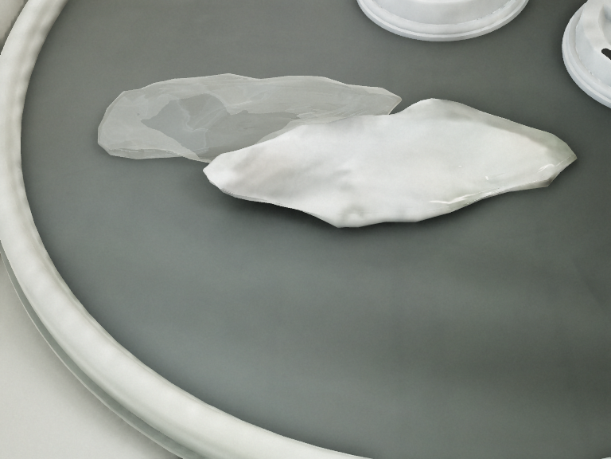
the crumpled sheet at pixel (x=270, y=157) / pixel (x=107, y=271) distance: 3.3 in
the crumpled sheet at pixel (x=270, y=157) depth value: 17.3 in
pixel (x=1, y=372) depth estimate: 17.0 in
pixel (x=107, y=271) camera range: 16.9 in
